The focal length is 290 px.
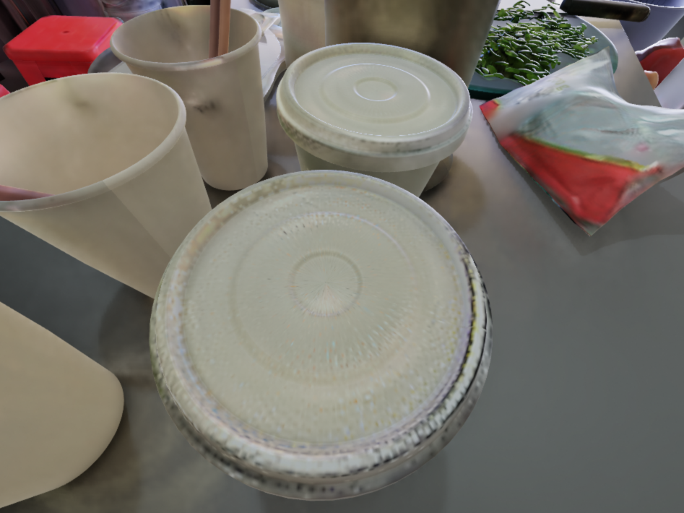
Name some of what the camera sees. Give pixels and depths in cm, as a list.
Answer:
- long thin brown rod [212, 19]: 17.2 cm
- chopped green vegetables [537, 53]: 31.6 cm

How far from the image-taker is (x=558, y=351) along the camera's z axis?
0.17 m

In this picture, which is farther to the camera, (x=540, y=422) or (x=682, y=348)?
(x=682, y=348)

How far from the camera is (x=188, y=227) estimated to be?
0.440ft

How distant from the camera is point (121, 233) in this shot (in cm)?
11.0

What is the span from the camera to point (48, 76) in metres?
0.99

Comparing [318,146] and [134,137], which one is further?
[134,137]

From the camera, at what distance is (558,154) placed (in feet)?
0.75

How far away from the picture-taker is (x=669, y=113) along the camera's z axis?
20.8cm

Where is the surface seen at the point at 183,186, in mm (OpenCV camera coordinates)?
(-66, -29, 120)

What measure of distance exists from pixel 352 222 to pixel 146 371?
146mm

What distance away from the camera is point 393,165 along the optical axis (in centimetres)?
10.2

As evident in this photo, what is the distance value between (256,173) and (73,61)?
125.1 centimetres

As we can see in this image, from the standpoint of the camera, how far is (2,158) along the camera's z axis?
0.380 feet

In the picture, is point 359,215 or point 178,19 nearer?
point 359,215

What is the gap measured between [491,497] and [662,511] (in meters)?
0.08

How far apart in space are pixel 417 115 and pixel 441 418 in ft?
0.34

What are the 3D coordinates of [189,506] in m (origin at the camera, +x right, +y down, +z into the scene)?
(-0.065, 0.107, 0.127)
